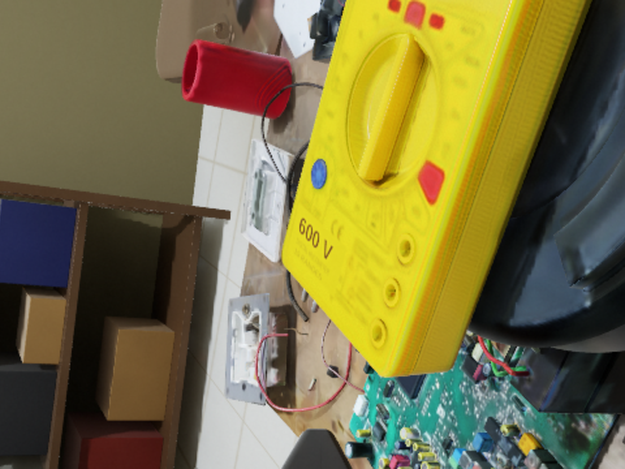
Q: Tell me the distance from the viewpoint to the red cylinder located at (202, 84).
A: 59 centimeters
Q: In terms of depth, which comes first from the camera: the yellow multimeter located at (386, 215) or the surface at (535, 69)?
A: the surface at (535, 69)
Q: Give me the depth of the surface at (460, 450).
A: 36 centimeters
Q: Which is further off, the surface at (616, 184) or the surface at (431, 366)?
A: the surface at (431, 366)
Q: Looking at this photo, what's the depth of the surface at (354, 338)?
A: 21 centimeters
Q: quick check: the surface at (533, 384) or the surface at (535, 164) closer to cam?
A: the surface at (535, 164)
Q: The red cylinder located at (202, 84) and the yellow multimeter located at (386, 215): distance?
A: 43 centimeters
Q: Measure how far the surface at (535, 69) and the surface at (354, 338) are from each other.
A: 9 centimeters
